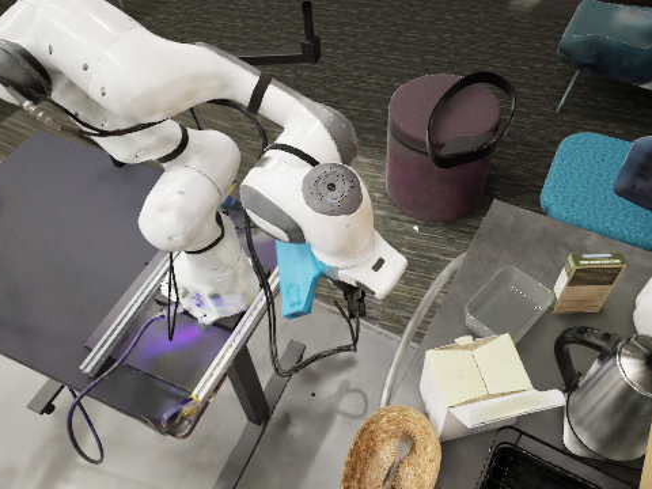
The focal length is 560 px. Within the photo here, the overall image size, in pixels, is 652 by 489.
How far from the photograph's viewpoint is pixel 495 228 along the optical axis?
1368 millimetres

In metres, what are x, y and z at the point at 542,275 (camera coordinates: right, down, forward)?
(0.501, 0.070, 1.274)

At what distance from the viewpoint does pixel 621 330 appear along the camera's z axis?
1.173 m

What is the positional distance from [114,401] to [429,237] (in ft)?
5.334

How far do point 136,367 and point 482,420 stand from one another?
0.734 meters

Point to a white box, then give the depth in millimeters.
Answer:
(484,398), 1093 millimeters

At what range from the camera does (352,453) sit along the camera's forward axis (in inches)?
39.07

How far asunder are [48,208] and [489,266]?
3.767 feet

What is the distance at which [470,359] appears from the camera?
98.4 centimetres

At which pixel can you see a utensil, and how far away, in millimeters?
[406, 446], 1027 millimeters

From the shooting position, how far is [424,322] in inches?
86.65

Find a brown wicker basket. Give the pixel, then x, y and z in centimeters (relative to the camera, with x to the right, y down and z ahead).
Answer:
(383, 428), at (10.9, 34.6, 104.8)

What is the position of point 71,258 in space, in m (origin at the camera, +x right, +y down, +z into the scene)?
(-0.625, 0.035, 1.401)

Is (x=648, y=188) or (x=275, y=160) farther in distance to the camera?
(x=648, y=188)

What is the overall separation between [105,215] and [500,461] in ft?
3.666

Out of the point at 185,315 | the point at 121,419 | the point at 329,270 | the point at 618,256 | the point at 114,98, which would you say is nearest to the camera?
the point at 114,98

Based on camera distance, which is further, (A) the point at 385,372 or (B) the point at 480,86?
(B) the point at 480,86

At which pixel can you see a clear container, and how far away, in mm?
[518, 304], 1219 mm

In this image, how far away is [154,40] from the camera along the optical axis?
2.268ft

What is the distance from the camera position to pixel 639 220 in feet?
6.185

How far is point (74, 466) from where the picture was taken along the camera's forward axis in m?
1.929
